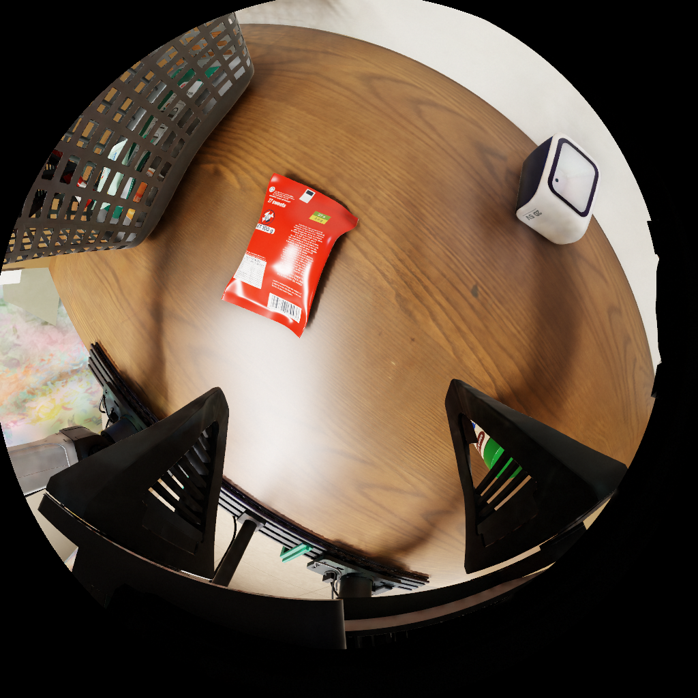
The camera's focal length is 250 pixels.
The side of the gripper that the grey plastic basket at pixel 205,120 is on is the left.
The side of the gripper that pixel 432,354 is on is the right.
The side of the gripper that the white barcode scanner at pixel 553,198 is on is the right.
